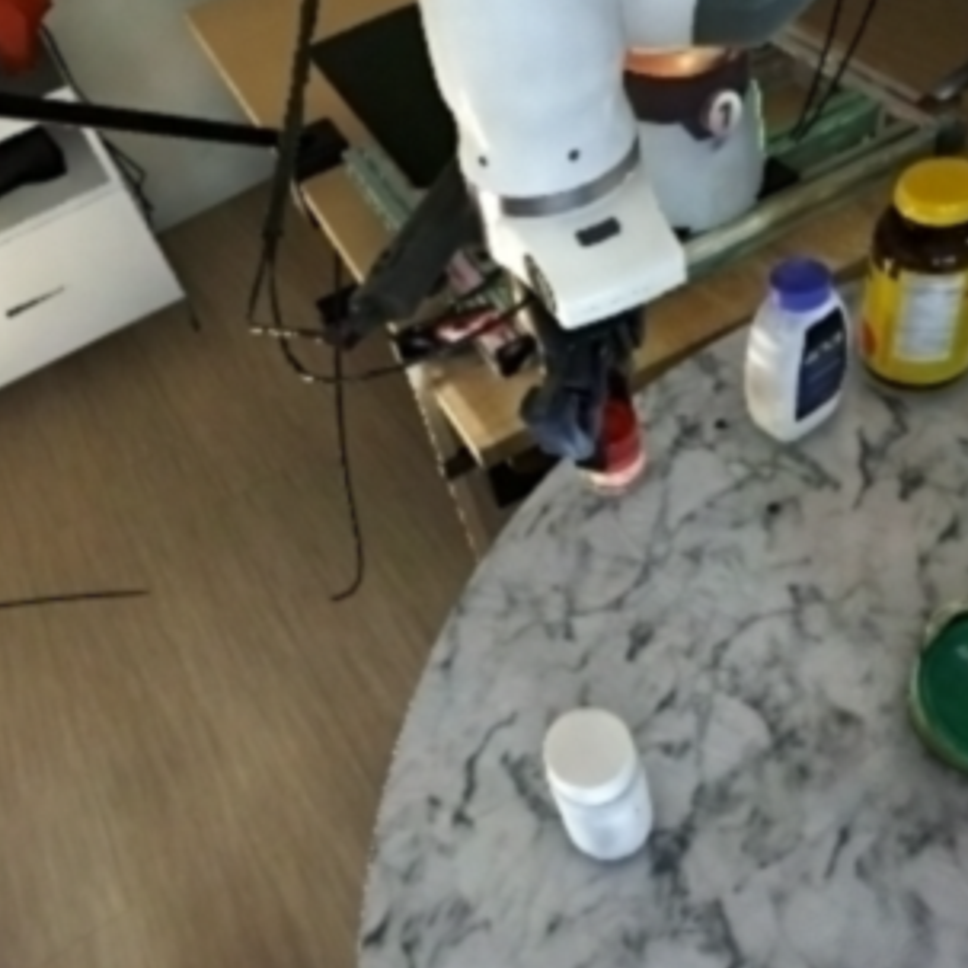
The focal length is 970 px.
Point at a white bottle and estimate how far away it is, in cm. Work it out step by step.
Position in the image: (797, 375)
Endpoints: (744, 364), (845, 364)
Size in pixels = 845 − 744 = 101 px
True size ≈ 7.3 cm
Depth = focal length × true size ÷ size in pixels = 970 × 7.3 ÷ 101 = 70.1 cm
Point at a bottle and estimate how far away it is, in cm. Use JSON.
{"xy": [915, 324], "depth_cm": 67.7}
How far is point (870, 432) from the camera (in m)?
0.714
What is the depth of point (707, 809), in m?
0.563
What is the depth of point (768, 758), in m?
0.575
